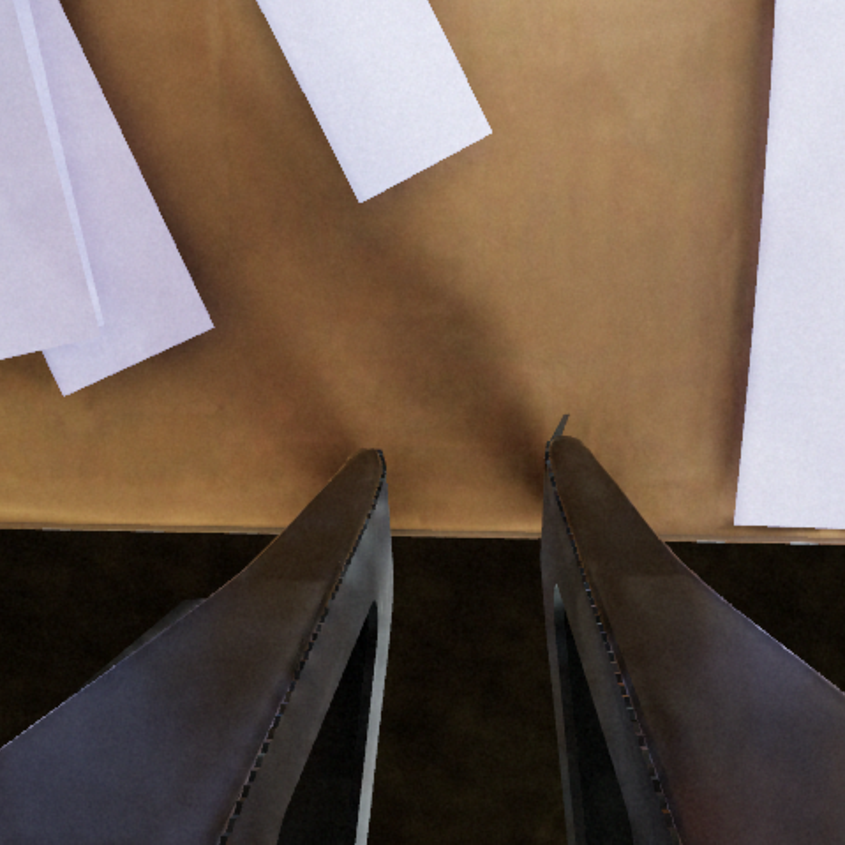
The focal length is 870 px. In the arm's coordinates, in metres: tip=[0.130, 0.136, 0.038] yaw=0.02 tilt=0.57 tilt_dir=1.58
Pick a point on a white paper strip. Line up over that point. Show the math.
White paper strip: at (397, 53)
Spot straight below the gripper: (468, 474)
Error right in the picture ≈ -0.009 m
Error up in the picture ≈ 0.052 m
Picture right, in the arm's axes = (cos(yaw), sin(yaw)) = (cos(0.02), sin(0.02)) = (1.000, 0.020)
Picture up, in the arm's axes = (-sin(yaw), cos(yaw)) = (-0.020, 1.000)
Move = error right * picture right + error up * picture up = -0.009 * (1.000, 0.020) + 0.052 * (-0.020, 1.000) = (-0.010, 0.052) m
New position = tip + move = (0.130, 0.136) + (-0.010, 0.052) = (0.120, 0.188) m
Length of the move = sqrt((-0.010)^2 + 0.052^2) = 0.053 m
Lined up to begin with (within 0.02 m)? 0.053 >= 0.02, so no
